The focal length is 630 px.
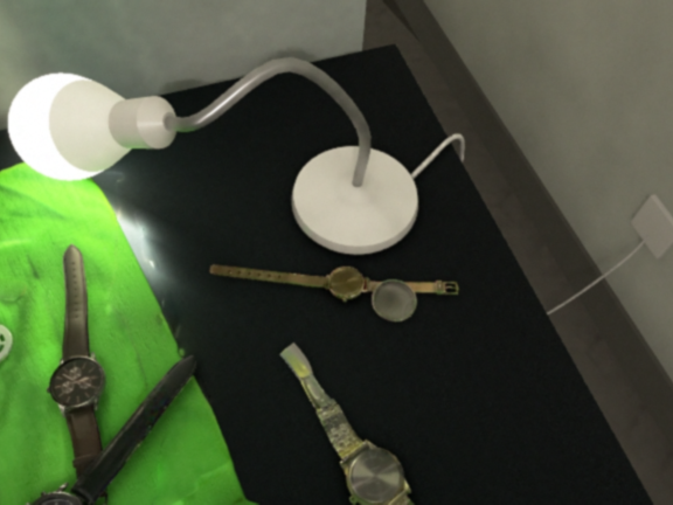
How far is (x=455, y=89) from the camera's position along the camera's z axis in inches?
62.28

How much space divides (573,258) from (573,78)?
14.26 inches

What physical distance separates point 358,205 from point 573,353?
32.98 inches

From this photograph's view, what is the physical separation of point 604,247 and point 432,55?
2.401ft

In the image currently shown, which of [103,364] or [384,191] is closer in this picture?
[103,364]

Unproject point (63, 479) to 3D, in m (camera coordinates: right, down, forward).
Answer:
(-0.198, 0.165, 0.461)

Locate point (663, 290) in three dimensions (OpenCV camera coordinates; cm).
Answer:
(55.7, 6.5, 106.6)

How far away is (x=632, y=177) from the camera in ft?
3.484

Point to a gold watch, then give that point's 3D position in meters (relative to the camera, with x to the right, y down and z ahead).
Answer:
[345,278], at (0.008, 0.023, 0.550)

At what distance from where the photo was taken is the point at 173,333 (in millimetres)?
525

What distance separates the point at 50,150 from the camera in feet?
1.602

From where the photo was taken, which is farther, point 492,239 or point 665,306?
point 665,306

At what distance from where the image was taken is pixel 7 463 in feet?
1.527

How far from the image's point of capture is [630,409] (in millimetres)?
1181

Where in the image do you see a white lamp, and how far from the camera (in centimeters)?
(60,125), 47.8 centimeters

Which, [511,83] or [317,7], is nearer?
[317,7]

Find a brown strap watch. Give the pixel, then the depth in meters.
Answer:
(81, 371), 0.494 meters

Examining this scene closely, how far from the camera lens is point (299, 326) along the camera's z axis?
0.532 meters

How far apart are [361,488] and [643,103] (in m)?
0.820

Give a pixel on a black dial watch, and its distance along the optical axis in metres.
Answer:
(94,477), 0.452 metres

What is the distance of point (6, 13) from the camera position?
1.945 feet
